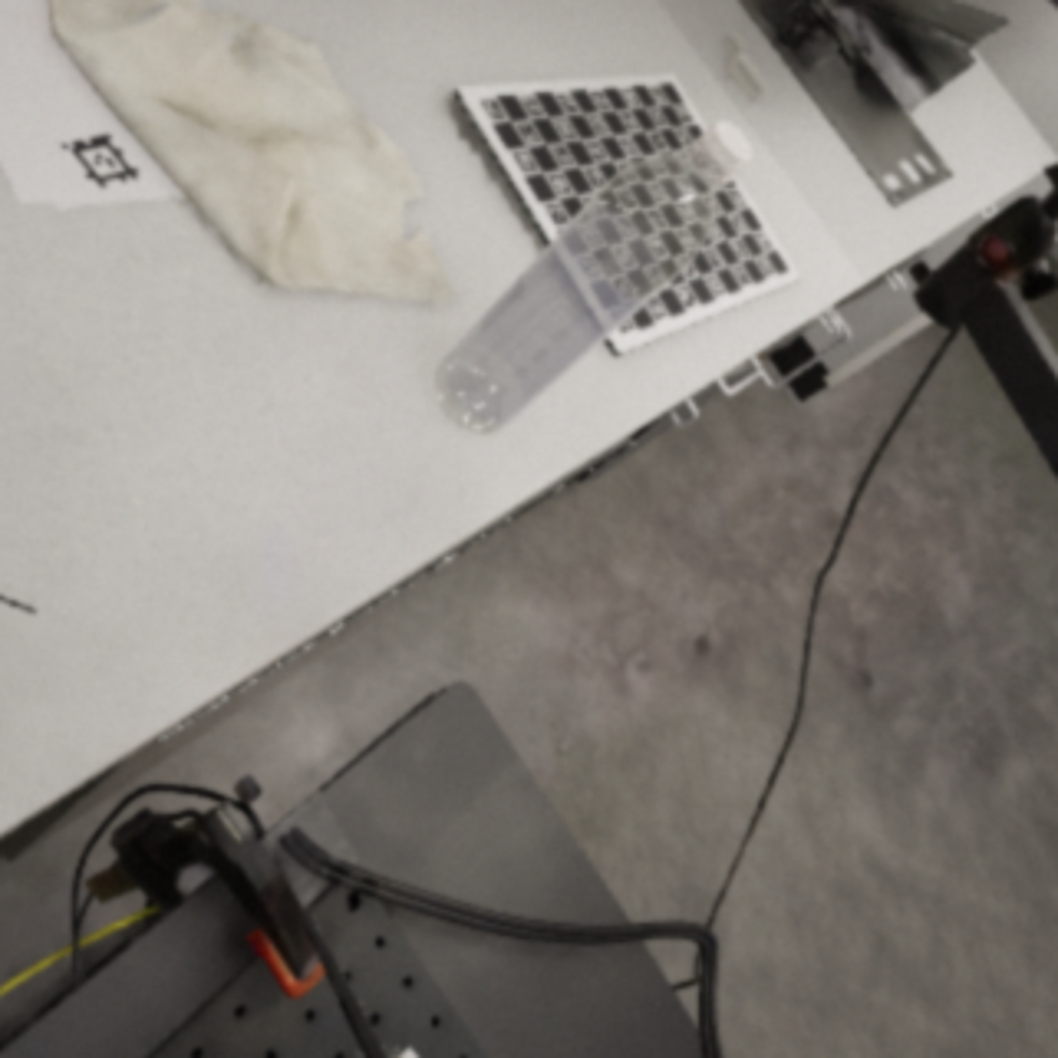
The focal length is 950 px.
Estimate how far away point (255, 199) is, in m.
0.702
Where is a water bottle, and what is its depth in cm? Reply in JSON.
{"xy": [657, 222], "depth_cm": 55.7}
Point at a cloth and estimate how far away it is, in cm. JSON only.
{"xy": [318, 202], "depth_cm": 72.8}
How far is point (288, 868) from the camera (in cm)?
50.4
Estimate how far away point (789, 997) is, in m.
1.764
